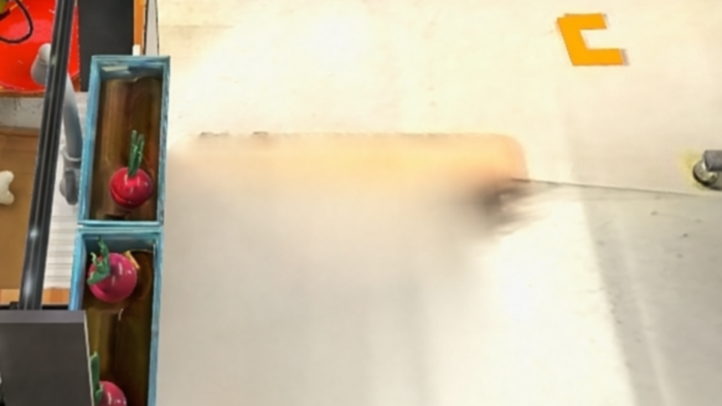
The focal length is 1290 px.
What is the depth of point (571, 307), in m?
2.306
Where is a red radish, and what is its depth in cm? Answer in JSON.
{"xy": [104, 273], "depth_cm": 141.6}
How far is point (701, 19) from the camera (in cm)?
283.6
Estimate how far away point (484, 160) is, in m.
2.522
